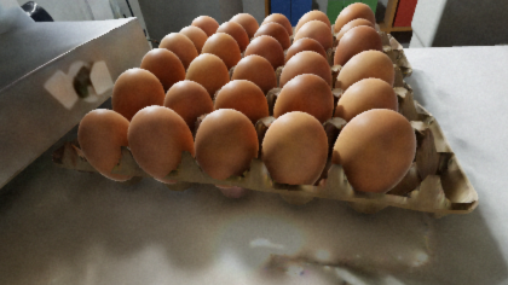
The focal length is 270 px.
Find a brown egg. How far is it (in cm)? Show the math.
Position in the image: (284, 147)
Opposite edges: (292, 184), (296, 111)
Size in pixels = √((296 − 292)² + (184 − 111)²) = 73 px
Real size ≈ 4.4 cm
Distance from the camera = focal length × real size / size in pixels = 270 × 4.4 / 73 = 16.3 cm
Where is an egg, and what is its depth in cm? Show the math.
Position in the image: (159, 135)
Opposite edges: (141, 168), (178, 115)
Size in pixels = √((178 − 141)² + (168 − 115)²) = 65 px
Real size ≈ 4.5 cm
Distance from the camera = focal length × real size / size in pixels = 270 × 4.5 / 65 = 18.7 cm
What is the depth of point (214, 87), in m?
0.25
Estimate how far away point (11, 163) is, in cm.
21.0
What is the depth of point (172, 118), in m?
0.18
